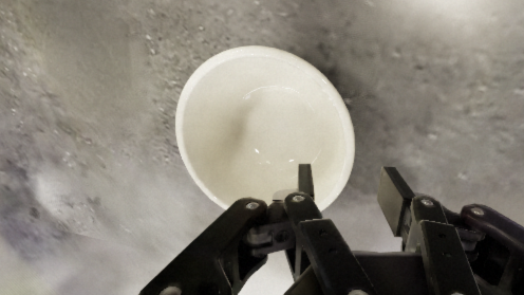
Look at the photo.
Q: The gripper tips — how far from the spot at pixel (86, 112)?
[1] 286 mm
[2] 172 mm
A: [1] 286 mm
